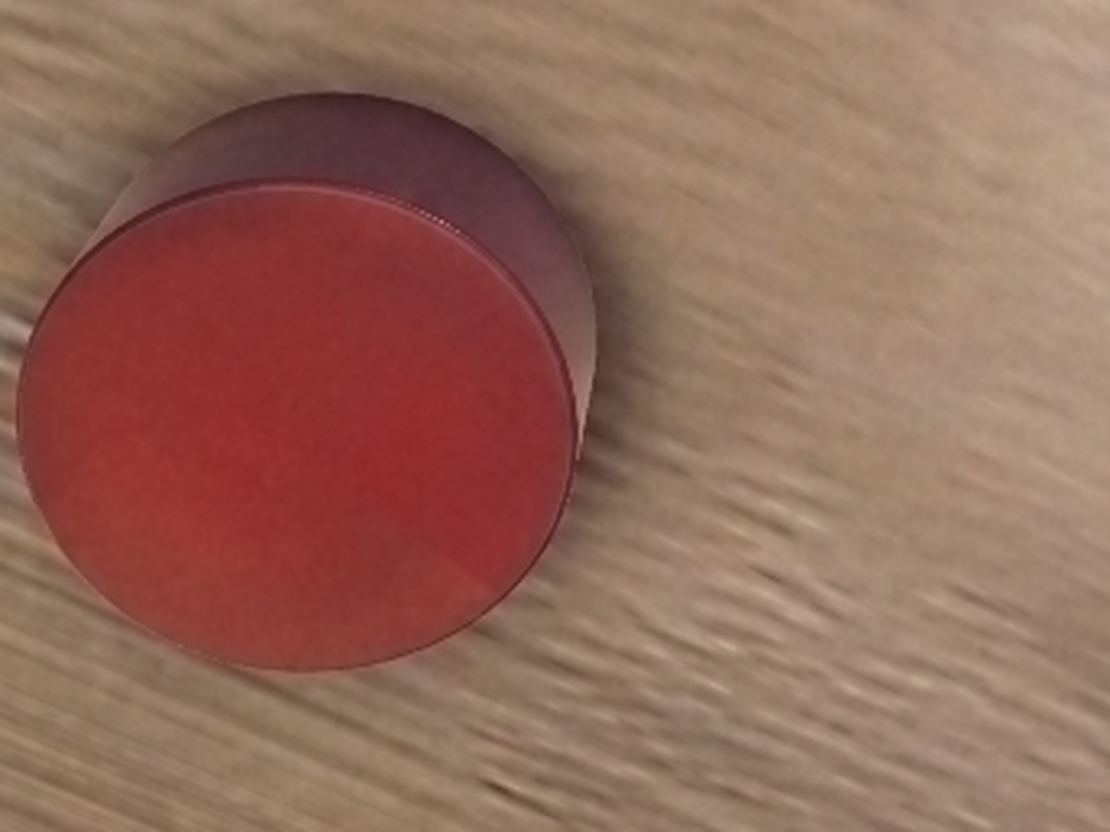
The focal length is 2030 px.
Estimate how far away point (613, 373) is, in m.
0.16
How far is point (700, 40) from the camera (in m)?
0.14
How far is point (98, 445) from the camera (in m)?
0.14
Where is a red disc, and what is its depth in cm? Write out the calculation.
Position in the image: (273, 403)
Edge pixels: (157, 634), (486, 139)
Span in pixels = √((486 − 157)² + (634 − 139)²) = 594 px
True span ≈ 4.4 cm
Distance from the camera = focal length × true span / span in pixels = 2030 × 4.4 / 594 = 15.0 cm
